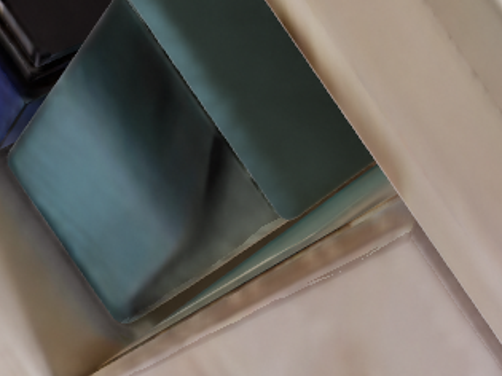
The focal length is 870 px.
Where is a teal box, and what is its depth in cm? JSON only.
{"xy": [134, 244], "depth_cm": 42.2}
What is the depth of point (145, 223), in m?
0.407
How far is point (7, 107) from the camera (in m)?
0.442
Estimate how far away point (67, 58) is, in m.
0.440
